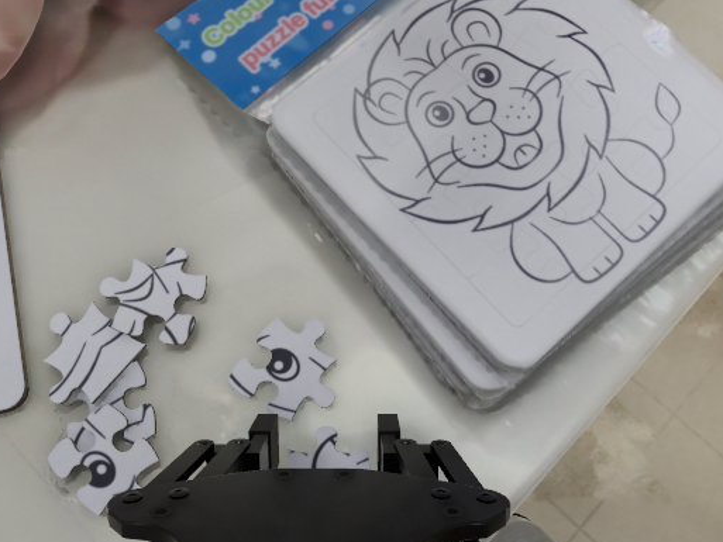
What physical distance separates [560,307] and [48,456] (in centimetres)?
18.9

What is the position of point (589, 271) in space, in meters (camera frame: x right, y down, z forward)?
(0.083, 0.001, 0.213)

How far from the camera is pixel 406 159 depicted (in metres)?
0.226

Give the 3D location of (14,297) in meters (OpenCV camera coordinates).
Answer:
(-0.130, 0.011, 0.223)

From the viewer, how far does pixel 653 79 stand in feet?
0.773

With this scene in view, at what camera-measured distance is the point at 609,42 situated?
0.240 meters

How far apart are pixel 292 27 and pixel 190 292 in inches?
4.41

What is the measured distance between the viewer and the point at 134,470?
0.204 metres

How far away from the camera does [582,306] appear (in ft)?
0.686

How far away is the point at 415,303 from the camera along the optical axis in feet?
0.712

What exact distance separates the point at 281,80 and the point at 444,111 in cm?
6.4

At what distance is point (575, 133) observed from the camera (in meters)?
0.229

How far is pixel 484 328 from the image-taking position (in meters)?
0.207

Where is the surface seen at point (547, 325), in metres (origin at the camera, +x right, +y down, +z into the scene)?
(0.066, 0.020, 0.207)

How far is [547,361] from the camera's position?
21.4cm
